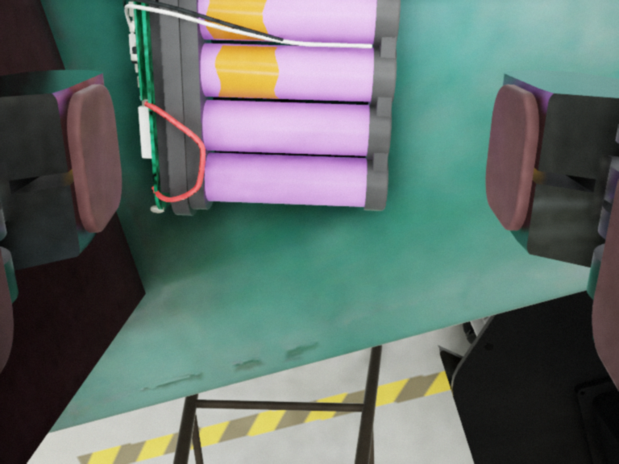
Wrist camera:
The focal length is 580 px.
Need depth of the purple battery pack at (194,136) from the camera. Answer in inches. Roughly 8.0 inches.
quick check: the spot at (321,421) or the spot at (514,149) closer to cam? The spot at (514,149).
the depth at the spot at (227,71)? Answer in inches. Roughly 8.0 inches.
